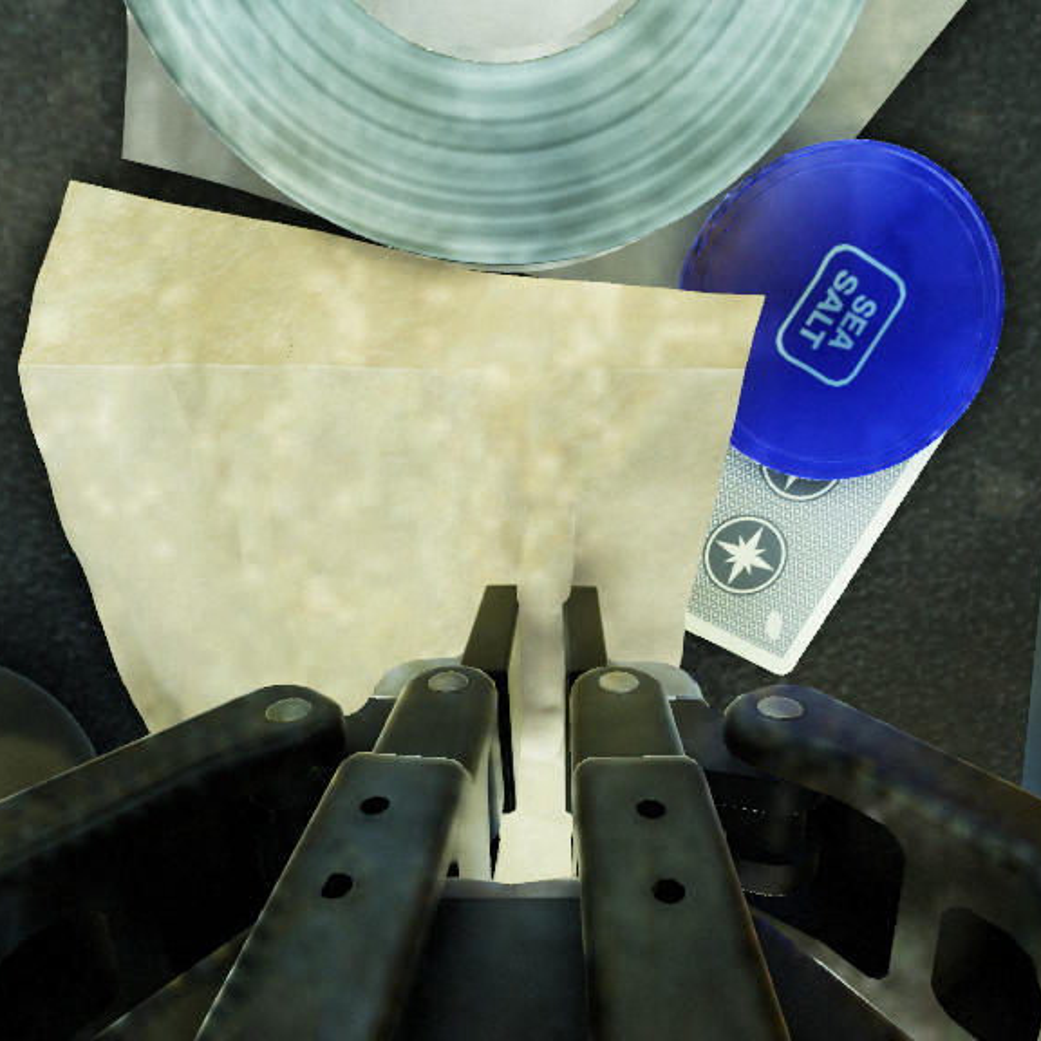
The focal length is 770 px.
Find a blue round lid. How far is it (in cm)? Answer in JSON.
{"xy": [908, 337], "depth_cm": 20.3}
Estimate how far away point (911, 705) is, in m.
0.241
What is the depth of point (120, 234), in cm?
18.9
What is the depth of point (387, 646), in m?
0.174
